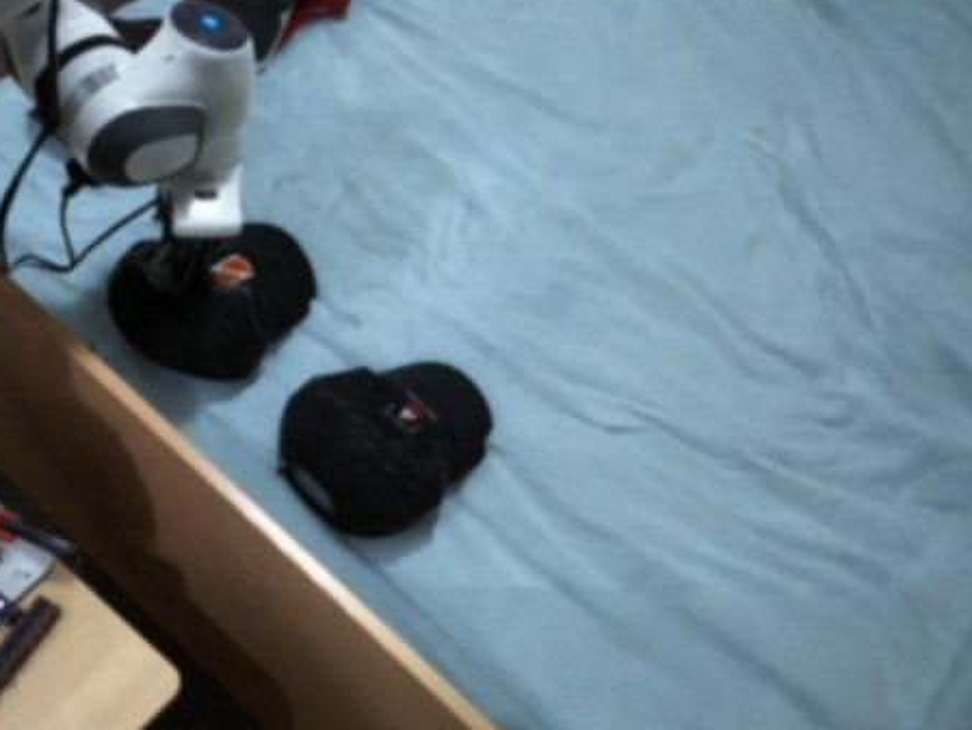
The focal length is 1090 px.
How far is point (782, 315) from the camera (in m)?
1.444
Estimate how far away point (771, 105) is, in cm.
162.0
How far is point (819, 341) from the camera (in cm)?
142.2
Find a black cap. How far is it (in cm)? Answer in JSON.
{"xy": [349, 434], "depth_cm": 114.5}
